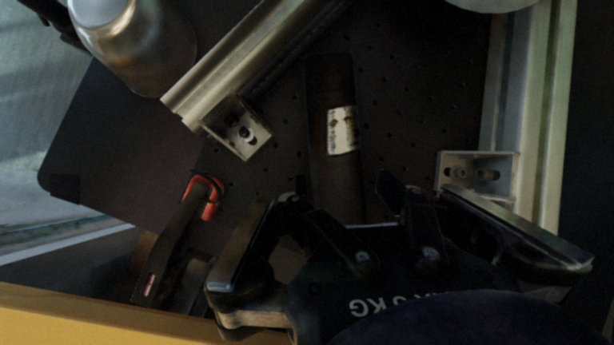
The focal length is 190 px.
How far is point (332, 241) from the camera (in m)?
0.079
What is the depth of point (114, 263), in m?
0.586
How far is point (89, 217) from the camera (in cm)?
51.5
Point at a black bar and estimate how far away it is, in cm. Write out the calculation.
Location: (339, 180)
Edge pixels: (308, 141), (359, 137)
Size in pixels = sqrt((359 - 308)^2 + (141 - 137)^2) = 51 px
Real size ≈ 4.3 cm
Distance = focal length * real size / size in pixels = 190 * 4.3 / 51 = 16.0 cm
